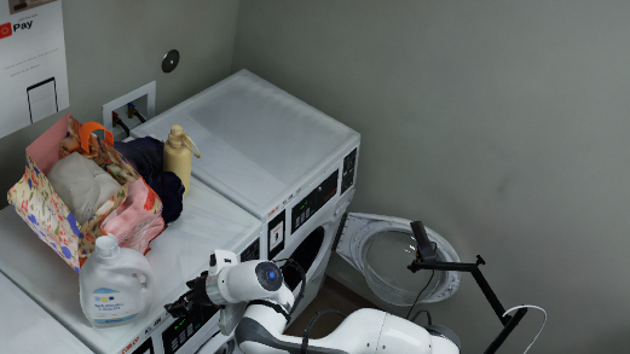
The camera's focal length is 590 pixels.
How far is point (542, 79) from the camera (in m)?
2.067
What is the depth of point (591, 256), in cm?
230.6
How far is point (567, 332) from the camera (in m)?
2.549
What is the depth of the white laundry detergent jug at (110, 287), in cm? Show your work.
True size ≈ 19.2 cm
Edge pixels: (79, 287), (153, 287)
Apparent size = 153 - 79 = 74 px
Depth = focal length · true size / apparent size = 590 · 19.2 / 74 = 153.1 cm
